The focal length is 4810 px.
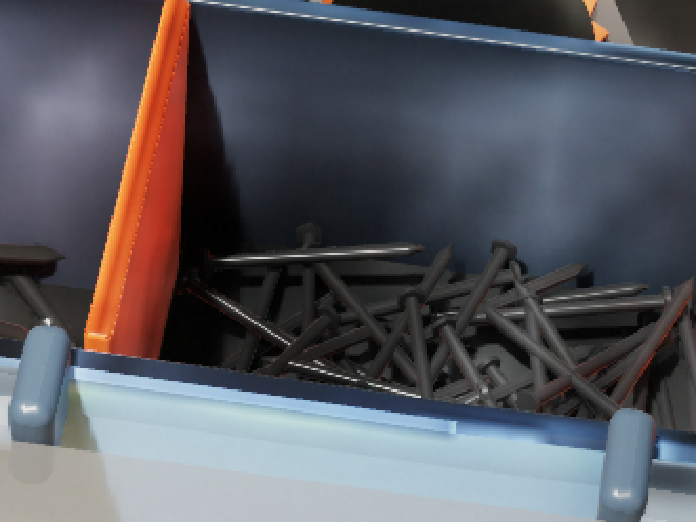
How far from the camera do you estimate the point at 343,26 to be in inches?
17.43

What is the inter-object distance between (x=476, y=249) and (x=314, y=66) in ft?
0.089

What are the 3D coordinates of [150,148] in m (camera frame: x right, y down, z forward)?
(-0.018, -0.010, 0.430)

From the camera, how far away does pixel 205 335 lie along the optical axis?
1.499ft

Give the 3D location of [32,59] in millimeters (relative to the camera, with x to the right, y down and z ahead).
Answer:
(-30, -19, 452)

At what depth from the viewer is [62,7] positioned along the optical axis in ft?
1.463

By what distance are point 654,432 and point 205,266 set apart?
0.066 metres

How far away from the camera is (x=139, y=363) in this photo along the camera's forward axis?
41.1 centimetres

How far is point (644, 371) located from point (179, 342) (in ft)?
0.144

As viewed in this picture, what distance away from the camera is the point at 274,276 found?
45.8 cm

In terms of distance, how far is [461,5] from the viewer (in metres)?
0.484

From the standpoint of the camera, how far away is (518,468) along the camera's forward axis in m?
0.411

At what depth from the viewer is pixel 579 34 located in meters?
0.482

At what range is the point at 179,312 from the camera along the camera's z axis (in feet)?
1.505

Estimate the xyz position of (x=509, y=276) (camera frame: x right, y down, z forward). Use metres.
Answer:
(0.015, 0.001, 0.457)

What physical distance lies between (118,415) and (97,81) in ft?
0.164

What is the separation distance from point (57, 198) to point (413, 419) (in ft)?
0.224

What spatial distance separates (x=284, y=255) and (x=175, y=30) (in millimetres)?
29
